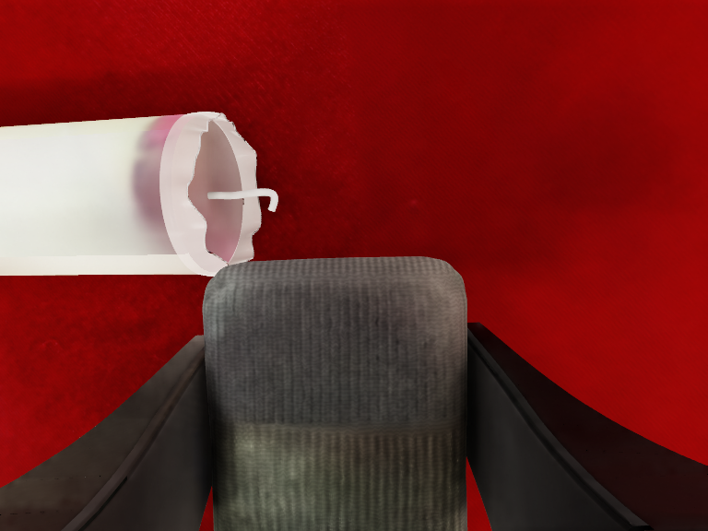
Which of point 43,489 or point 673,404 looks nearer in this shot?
point 43,489

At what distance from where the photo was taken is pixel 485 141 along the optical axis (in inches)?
6.28

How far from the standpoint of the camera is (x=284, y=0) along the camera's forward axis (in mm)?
167

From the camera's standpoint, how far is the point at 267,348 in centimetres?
9.6

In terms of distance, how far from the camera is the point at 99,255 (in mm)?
142

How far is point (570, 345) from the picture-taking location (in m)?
0.161

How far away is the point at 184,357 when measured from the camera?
102mm

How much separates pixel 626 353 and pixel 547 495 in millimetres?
105

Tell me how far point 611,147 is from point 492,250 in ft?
0.155

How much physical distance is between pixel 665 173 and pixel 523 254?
48 millimetres

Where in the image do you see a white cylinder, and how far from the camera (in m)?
(179, 221), 0.130 m

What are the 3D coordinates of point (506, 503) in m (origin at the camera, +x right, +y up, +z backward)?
(0.027, -0.042, -0.088)

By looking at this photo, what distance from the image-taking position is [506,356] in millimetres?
98

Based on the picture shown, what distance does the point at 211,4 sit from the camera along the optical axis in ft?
0.562

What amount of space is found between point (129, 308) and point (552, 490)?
0.164 meters

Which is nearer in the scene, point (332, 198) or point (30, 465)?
point (332, 198)

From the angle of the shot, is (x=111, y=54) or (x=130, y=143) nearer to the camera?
(x=130, y=143)

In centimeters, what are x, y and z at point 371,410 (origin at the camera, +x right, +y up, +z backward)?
(0.3, -2.8, -9.6)
